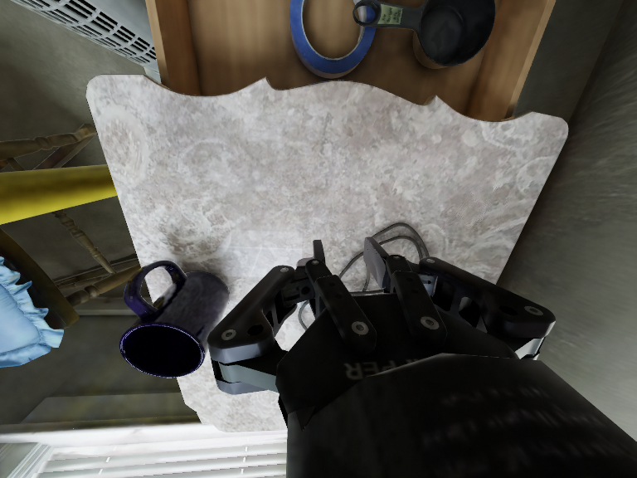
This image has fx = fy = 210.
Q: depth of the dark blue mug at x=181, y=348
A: 0.267m
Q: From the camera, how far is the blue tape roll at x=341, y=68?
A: 0.275m
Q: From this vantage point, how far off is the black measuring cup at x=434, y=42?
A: 0.290m
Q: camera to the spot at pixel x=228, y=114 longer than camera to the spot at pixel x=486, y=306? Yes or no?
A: yes
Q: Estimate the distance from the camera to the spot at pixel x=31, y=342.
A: 0.466m
